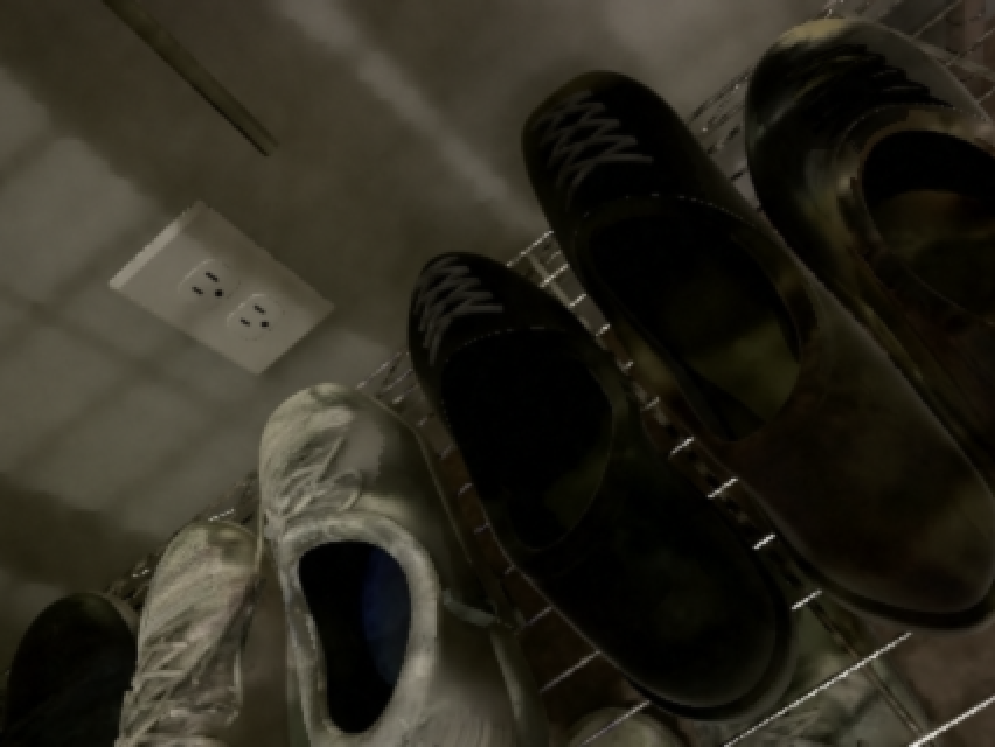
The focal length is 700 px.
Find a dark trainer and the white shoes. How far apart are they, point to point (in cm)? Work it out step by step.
Dark trainer: at (552, 521), depth: about 33.8 cm
White shoes: at (398, 626), depth: about 35.8 cm
Offset in the image plane: about 9.6 cm
Depth offset = 35.8 - 33.8 = 2.0 cm
Distance = sqrt(offset in the image plane^2 + depth offset^2) = sqrt(9.6^2 + 2.0^2) = 9.8 cm
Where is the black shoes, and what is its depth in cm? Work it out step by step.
Position in the image: (746, 295)
Edges: (543, 100), (982, 629)
Span in pixels = sqrt((982 - 543)^2 + (629 - 100)^2) = 687 px
Physical span: about 29.9 cm
Depth = focal length * physical span / span in pixels = 700 * 29.9 / 687 = 30.5 cm
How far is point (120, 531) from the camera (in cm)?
54.4
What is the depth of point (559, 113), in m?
0.368
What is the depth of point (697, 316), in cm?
33.6
